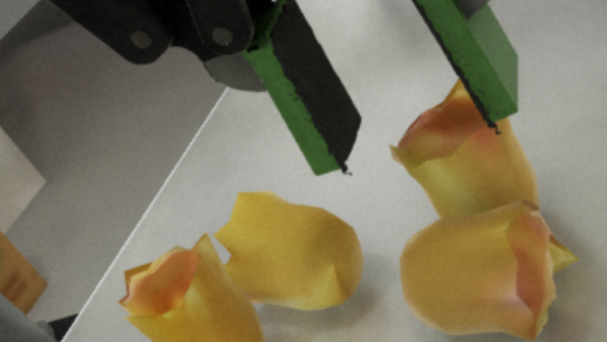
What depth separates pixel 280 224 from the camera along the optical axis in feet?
0.942

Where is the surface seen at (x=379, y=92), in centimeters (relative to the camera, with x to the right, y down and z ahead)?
(2.8, -2.8, 38.1)

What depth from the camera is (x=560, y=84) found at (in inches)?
12.51

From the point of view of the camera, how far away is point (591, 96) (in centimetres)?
30.3

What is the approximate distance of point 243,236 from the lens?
0.968 ft

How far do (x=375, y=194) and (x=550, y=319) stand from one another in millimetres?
97

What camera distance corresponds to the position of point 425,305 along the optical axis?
24.1cm

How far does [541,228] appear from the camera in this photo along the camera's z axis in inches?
9.46

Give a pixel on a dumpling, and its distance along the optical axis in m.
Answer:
(488, 285), 0.229 m

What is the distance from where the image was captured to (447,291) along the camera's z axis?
0.775 feet

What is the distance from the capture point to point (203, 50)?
0.247m

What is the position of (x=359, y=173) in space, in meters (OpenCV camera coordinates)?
(0.018, 0.001, 0.341)
